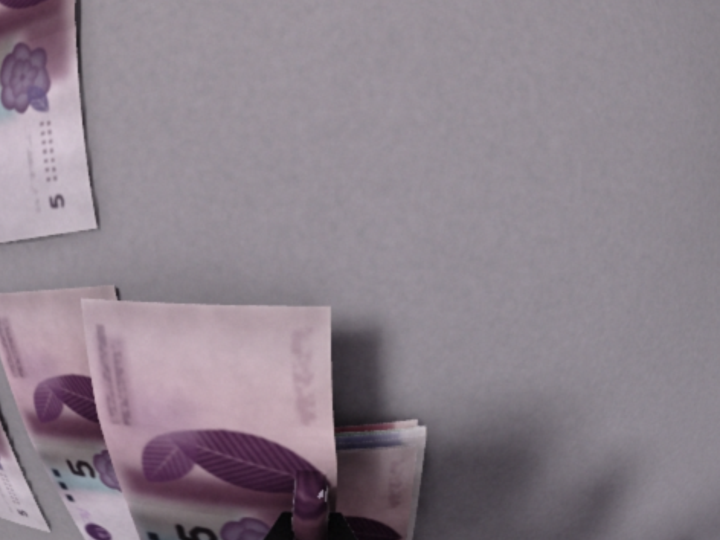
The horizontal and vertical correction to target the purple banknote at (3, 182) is 4.3 inches to the left and 3.8 inches up.
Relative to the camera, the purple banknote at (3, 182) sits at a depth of 4.8 inches.
